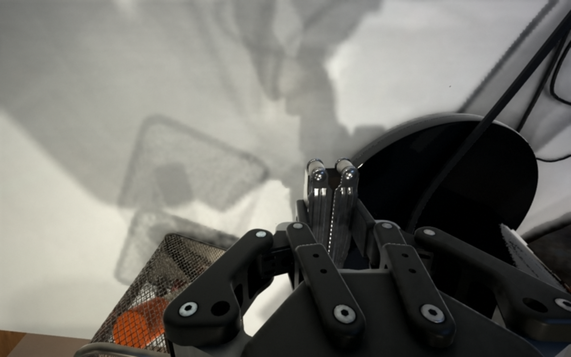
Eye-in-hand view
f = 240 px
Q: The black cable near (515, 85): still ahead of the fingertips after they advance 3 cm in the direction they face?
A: nope
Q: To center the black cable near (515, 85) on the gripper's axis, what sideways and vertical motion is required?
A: It's 0.123 m right and 0.082 m up in the gripper's frame.
